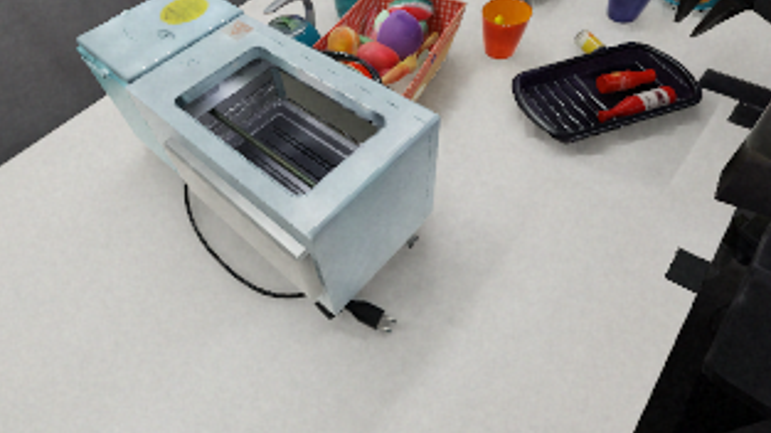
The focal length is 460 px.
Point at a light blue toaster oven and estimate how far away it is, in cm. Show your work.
Position in the image: (195, 52)
Opposite edges: (139, 5), (411, 238)
Apparent size = sqrt((411 - 139)^2 + (238 - 5)^2) = 358 px
Actual size ≈ 47.2 cm
Depth = focal length * actual size / apparent size = 460 * 47.2 / 358 = 60.6 cm
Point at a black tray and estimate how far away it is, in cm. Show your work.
Position in the image: (572, 92)
Opposite edges: (524, 113), (684, 67)
Apparent size = sqrt((684 - 524)^2 + (113 - 67)^2) = 166 px
Actual size ≈ 25.8 cm
Depth = focal length * actual size / apparent size = 460 * 25.8 / 166 = 71.5 cm
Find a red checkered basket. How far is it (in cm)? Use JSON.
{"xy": [365, 11], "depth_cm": 79.6}
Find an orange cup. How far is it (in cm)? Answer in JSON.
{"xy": [501, 35], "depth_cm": 74.0}
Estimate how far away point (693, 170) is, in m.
0.614
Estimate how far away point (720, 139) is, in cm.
64.1
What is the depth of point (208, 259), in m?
0.615
